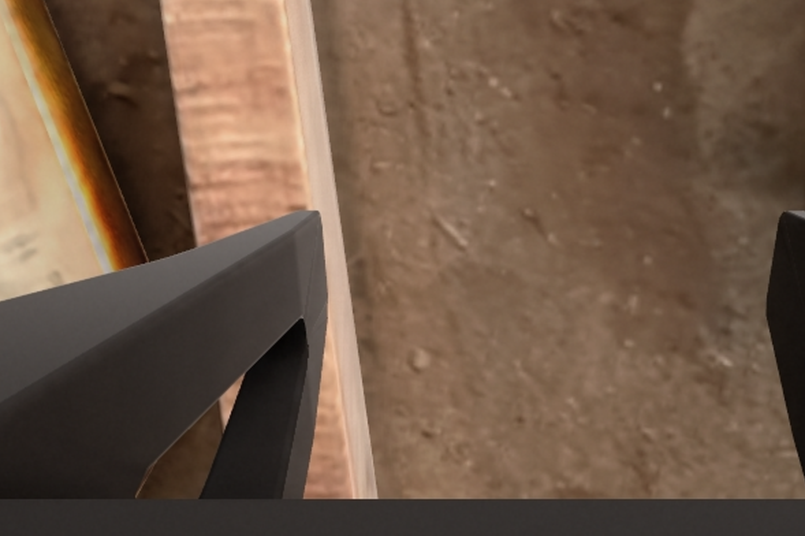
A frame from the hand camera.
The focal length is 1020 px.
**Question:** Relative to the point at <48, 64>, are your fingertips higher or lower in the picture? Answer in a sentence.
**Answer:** In the picture, the fingertips appear lower than the point at <48, 64>.

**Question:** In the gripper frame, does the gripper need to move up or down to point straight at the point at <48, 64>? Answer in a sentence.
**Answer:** To aim directly at the point at <48, 64>, the end effector must shift, in its own frame, down.

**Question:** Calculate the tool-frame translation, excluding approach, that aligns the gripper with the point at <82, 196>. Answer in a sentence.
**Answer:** The alignment correction needed for the point at <82, 196> in the gripper's own frame is 12.7 cm to the left and 7.9 cm down.

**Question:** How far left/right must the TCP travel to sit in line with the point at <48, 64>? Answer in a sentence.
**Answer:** The side-to-side move that centers the gripper on the point at <48, 64> is 14.2 cm to the left.

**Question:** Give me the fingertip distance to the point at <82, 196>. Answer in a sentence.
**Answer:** The distance from the fingertips to the point at <82, 196> is 22.4 cm.

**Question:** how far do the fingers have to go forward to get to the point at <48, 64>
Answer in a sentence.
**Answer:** Measured along the approach axis, the fingertips are short of the point at <48, 64> by 19.5 cm.

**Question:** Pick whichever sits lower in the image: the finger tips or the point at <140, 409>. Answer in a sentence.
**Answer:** In the image, the point at <140, 409> appears lower than the finger tips.

